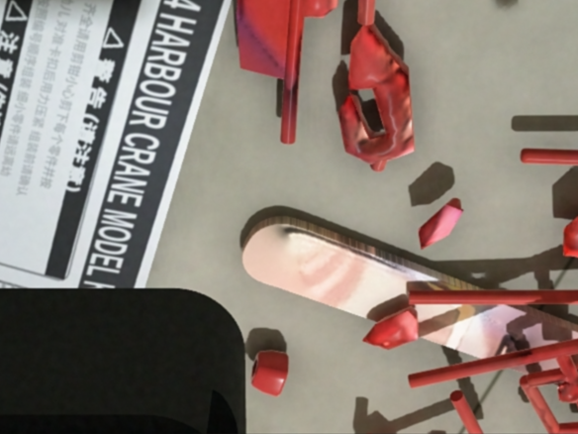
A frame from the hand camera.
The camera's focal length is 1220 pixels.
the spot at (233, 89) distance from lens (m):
0.219
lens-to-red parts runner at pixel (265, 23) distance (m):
0.207
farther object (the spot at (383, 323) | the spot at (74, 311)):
spot at (383, 323)
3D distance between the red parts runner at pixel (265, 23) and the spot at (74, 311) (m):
0.114
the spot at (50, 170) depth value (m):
0.226
